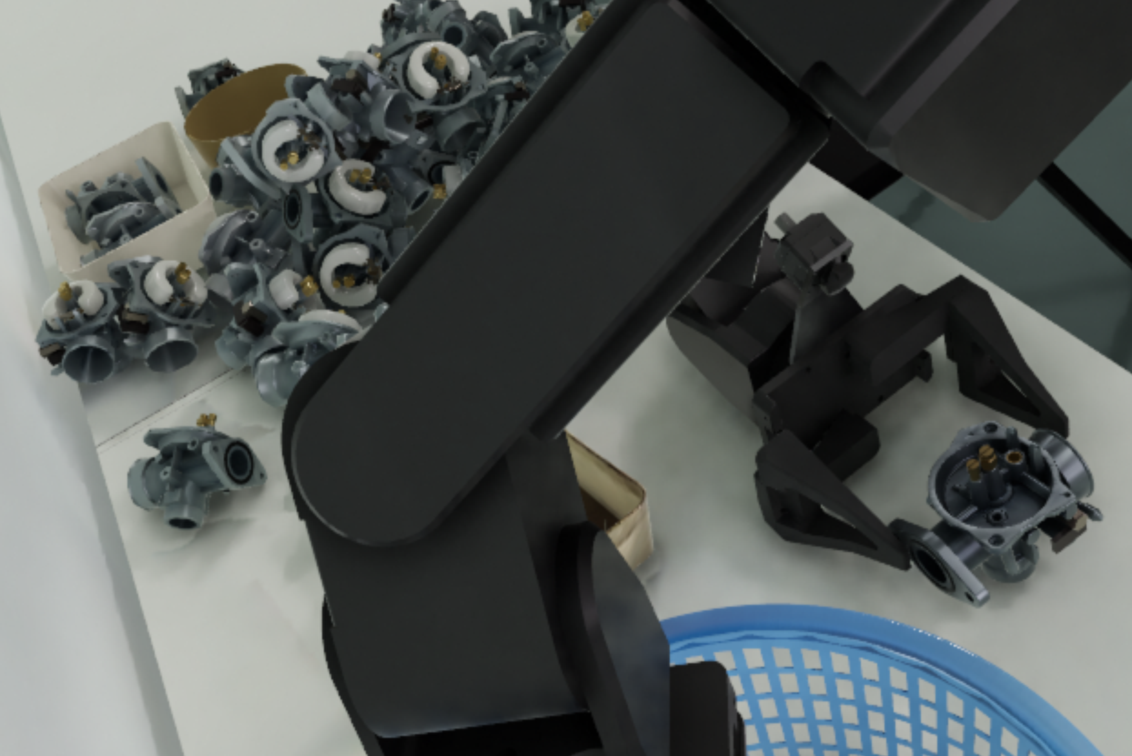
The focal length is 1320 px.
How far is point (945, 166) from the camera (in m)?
0.280
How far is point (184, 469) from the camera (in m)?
0.792
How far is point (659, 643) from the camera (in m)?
0.396
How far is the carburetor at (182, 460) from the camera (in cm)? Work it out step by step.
Physical size ≈ 5.2 cm
Edge pixels: (159, 428), (209, 498)
Size in pixels = √((209 − 159)² + (498 − 428)²) = 86 px
Depth = focal length × physical size / size in pixels = 1320 × 5.2 / 86 = 79.8 cm
